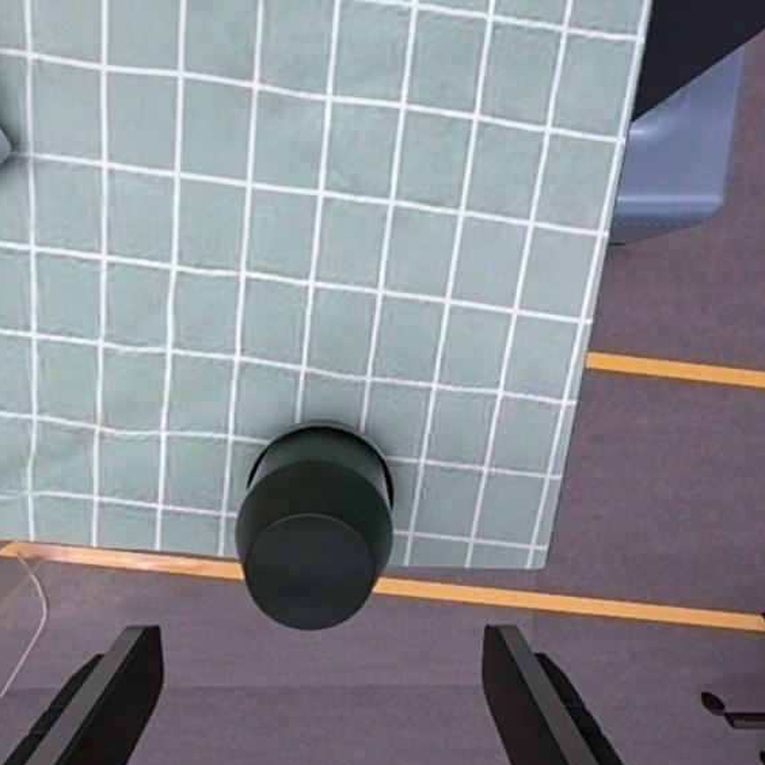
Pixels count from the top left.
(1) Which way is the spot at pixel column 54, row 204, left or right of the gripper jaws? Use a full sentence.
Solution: With the gripper as reference, the spot at pixel column 54, row 204 sits to the left.
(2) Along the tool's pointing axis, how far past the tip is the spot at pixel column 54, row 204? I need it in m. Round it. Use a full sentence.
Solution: For the fingertips to be even with the spot at pixel column 54, row 204, the arm must advance 0.10 m.
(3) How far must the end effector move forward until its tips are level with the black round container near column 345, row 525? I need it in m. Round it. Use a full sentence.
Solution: In the gripper's forward direction, the gap from the tips to the black round container near column 345, row 525 measures 0.03 m.
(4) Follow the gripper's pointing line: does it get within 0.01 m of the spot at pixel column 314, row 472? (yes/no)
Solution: no
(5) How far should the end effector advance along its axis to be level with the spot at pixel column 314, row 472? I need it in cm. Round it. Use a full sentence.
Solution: Only counting the approach direction, the spot at pixel column 314, row 472 is forward of the fingertip plane by 5 cm.
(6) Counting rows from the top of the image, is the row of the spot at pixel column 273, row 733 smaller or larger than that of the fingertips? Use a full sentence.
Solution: The row number is larger for the spot at pixel column 273, row 733.
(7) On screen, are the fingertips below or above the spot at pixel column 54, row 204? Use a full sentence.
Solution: In the photo, the fingertips are below the spot at pixel column 54, row 204.
